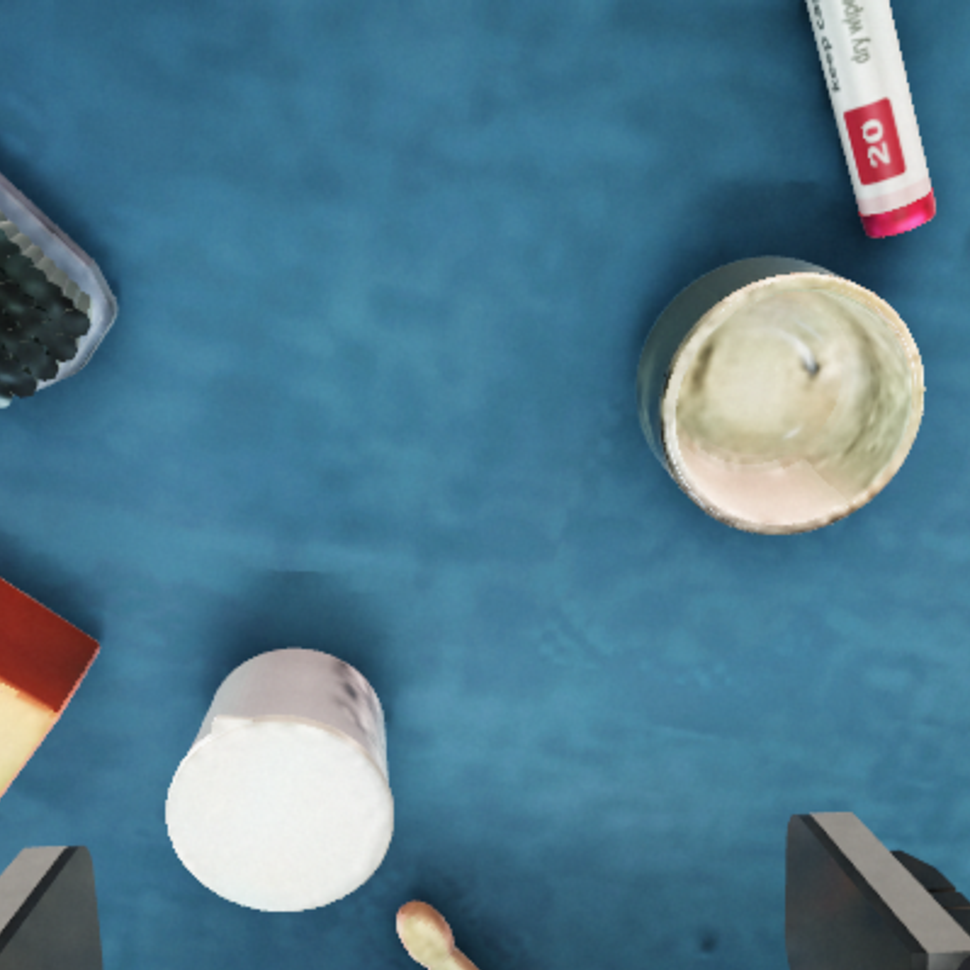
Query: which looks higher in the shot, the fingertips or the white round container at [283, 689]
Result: The white round container at [283, 689].
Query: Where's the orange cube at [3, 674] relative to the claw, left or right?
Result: Left.
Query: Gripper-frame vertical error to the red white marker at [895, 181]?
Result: Up by 10.6 cm.
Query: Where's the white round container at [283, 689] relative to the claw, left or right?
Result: Left.
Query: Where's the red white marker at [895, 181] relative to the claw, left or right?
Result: Right.
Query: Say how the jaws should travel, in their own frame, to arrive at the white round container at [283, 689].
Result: Left by 3.9 cm; down by 1.4 cm; forward by 14.0 cm.
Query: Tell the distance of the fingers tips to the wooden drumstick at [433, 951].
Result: ~20.1 cm.
